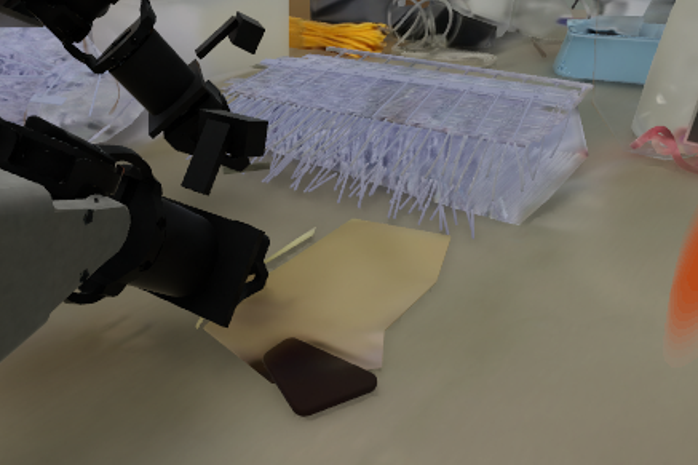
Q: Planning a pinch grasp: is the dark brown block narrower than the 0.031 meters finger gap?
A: No
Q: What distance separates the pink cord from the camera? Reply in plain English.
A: Estimated at 0.73 meters.
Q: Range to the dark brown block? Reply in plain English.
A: The dark brown block sits about 0.39 meters away.
